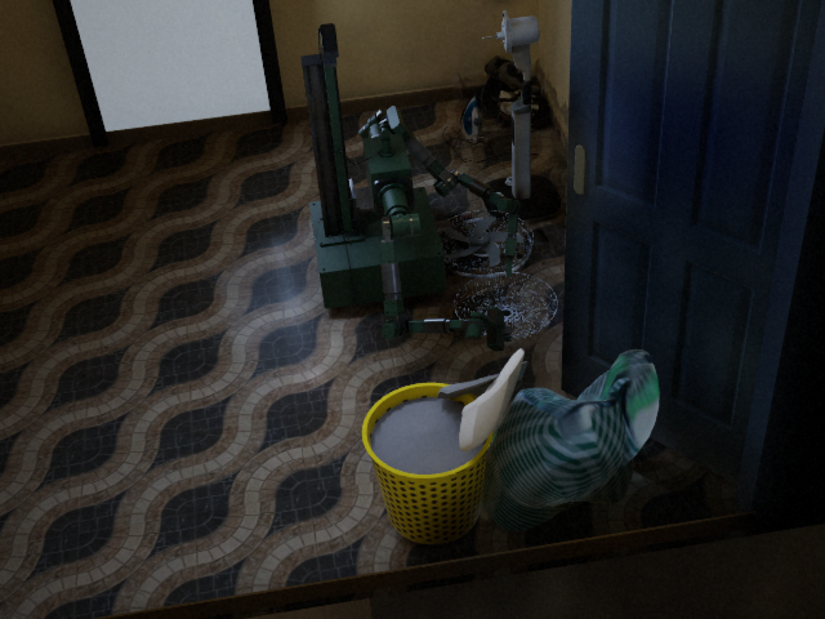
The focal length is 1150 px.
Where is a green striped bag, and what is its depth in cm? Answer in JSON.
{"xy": [571, 442], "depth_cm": 346.5}
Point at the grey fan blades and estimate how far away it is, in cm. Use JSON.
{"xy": [476, 246], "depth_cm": 502.0}
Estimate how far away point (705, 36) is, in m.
3.092
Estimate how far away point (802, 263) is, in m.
3.104
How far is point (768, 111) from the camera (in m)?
3.080
